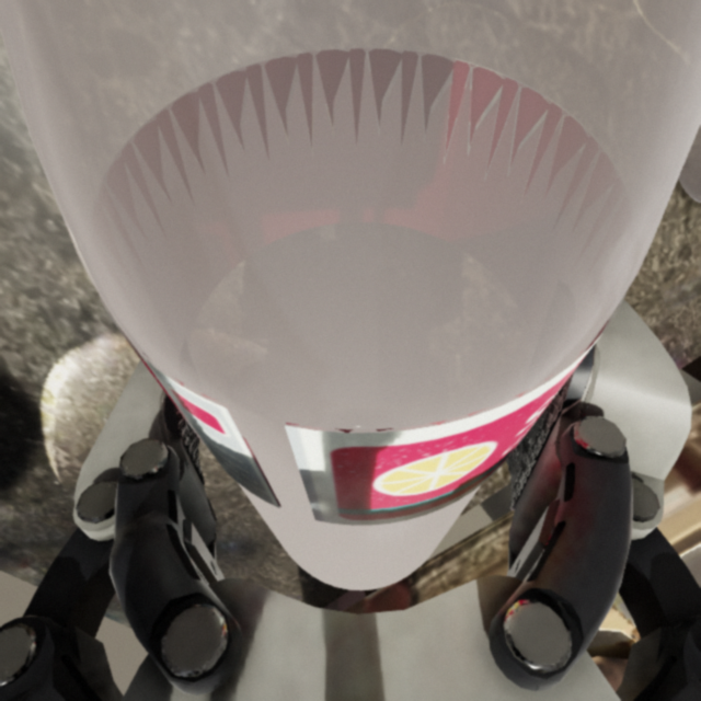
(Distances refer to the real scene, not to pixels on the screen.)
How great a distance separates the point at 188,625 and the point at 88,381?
0.707ft

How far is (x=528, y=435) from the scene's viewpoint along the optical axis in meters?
0.118

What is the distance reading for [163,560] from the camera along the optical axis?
0.216 ft

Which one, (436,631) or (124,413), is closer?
(436,631)

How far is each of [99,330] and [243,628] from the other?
20.2 centimetres

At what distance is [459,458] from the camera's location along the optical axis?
7.0cm

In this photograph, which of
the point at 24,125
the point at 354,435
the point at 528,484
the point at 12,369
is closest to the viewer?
the point at 354,435

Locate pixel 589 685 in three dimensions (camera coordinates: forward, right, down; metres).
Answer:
(0.062, 0.030, 0.042)

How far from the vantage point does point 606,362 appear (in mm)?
84

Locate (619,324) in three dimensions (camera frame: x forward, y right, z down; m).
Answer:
(0.088, 0.048, -0.005)

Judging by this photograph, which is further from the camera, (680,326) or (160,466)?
(680,326)

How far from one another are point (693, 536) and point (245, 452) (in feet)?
1.184

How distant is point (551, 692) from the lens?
0.200 feet

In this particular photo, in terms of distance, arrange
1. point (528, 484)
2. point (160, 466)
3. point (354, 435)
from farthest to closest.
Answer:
point (528, 484), point (160, 466), point (354, 435)

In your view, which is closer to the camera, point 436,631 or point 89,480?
point 436,631

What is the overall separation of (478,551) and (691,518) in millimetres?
136

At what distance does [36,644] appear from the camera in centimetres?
7.2

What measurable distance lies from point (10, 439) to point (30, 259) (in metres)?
0.101

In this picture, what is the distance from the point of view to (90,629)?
8.5 centimetres

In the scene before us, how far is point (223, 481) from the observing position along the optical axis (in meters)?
0.292

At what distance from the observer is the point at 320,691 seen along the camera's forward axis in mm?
61

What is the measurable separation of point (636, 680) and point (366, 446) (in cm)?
6.0

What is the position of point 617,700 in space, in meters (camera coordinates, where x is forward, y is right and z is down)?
(0.060, 0.033, 0.043)
